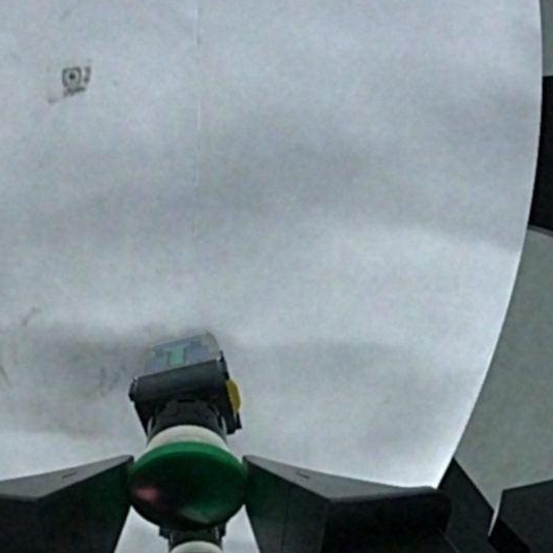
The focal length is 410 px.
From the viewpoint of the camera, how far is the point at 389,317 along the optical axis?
0.753 ft

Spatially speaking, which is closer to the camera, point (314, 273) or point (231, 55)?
point (231, 55)

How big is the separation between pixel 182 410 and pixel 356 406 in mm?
140

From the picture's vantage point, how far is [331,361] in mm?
228

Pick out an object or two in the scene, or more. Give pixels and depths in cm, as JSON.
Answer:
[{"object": "green button", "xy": [213, 485], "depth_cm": 10.8}]

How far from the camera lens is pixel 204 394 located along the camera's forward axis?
14.7cm

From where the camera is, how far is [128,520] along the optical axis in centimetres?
22.7

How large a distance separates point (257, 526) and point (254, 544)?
0.20 meters

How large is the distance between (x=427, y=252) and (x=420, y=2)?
143 millimetres

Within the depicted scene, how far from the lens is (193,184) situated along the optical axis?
0.19 metres

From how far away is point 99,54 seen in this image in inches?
6.37

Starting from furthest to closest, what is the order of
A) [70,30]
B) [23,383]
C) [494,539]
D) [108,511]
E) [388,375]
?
1. [388,375]
2. [23,383]
3. [70,30]
4. [108,511]
5. [494,539]

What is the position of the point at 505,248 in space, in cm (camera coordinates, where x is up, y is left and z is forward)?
(2.5, -14.7, 23.8)

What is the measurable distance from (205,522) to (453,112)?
232 millimetres

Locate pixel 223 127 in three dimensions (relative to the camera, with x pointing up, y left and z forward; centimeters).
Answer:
(7.0, 2.2, 18.4)

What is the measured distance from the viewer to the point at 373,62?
0.19 m

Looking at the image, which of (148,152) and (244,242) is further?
(244,242)

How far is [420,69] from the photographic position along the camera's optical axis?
7.80 inches
